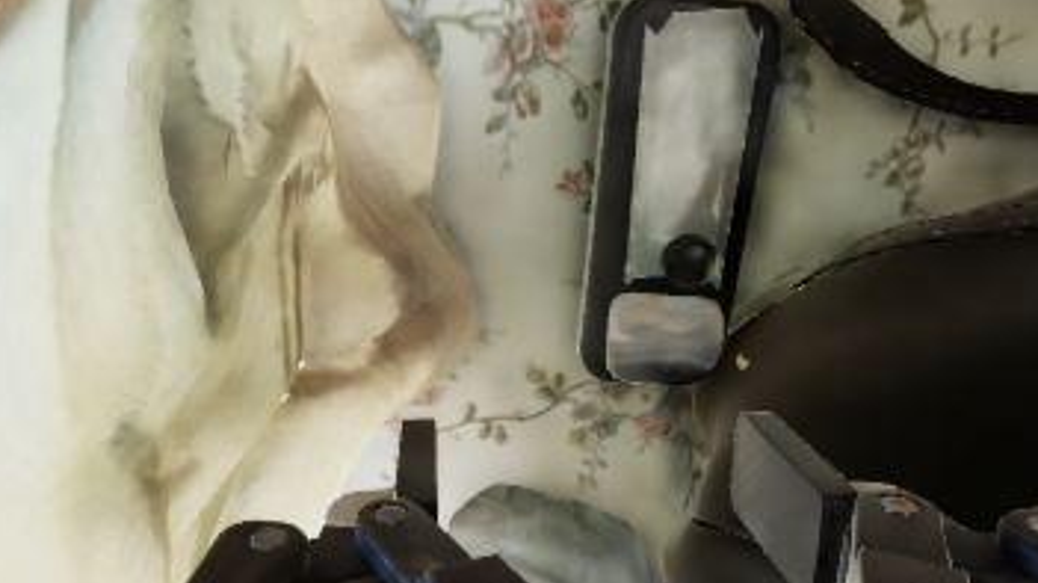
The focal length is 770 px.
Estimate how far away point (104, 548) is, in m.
0.165
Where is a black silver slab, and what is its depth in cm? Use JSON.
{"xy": [696, 217], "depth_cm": 27.4}
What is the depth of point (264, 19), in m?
0.149
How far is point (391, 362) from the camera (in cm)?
23.2
